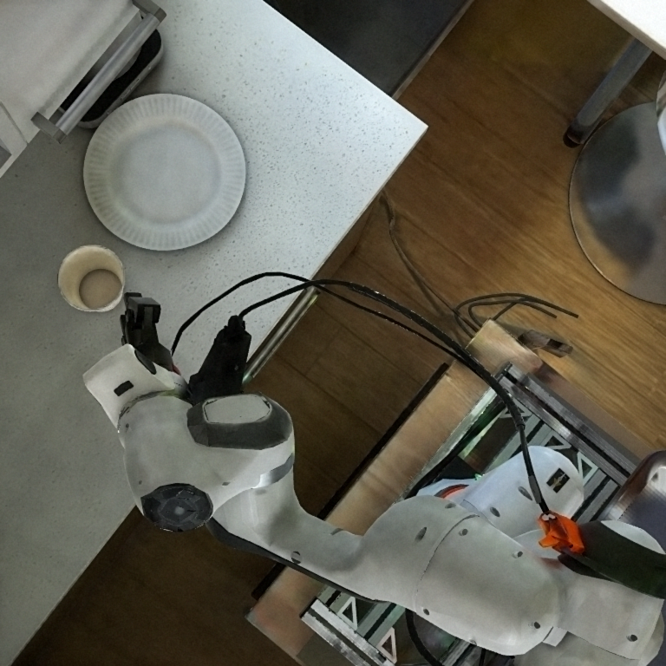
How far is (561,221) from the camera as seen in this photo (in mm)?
2766

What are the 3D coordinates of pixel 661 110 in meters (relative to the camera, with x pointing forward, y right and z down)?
(2.205, 0.575, -0.390)

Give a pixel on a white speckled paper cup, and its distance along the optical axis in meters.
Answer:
(84,272), 1.755 meters

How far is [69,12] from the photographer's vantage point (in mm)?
1147

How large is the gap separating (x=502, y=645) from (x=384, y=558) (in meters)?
0.14

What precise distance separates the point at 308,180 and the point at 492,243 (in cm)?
101.8

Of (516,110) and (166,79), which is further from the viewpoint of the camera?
(516,110)

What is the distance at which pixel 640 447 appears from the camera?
195.0 centimetres

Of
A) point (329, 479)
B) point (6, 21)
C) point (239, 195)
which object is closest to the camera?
point (6, 21)

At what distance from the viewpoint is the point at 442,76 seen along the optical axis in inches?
109.83

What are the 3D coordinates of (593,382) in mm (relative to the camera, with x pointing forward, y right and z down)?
(2727, 564, 108)

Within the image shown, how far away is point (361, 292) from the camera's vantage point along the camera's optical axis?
142.7cm

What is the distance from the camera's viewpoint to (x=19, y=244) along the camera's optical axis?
1771mm

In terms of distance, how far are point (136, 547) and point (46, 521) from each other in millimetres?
917

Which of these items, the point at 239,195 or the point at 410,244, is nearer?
the point at 239,195

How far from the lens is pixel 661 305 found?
2.76 metres

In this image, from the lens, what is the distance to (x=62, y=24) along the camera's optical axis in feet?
3.77

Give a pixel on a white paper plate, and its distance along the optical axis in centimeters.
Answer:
(152, 148), 179.7 centimeters

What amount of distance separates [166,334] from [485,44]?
134.8cm
